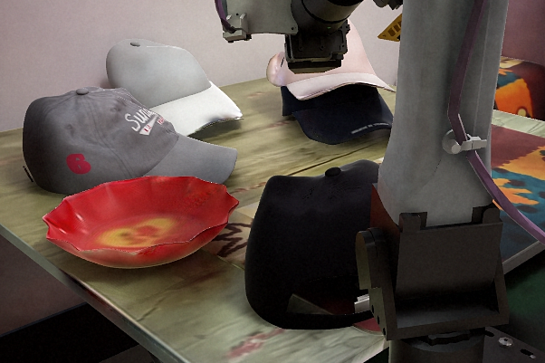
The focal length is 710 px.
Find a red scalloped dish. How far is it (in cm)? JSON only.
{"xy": [79, 224], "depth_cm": 77.4}
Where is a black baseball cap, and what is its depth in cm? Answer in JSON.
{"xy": [297, 242], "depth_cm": 59.9}
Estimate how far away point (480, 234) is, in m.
0.429
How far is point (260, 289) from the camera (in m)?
0.617
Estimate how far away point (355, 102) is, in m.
1.124
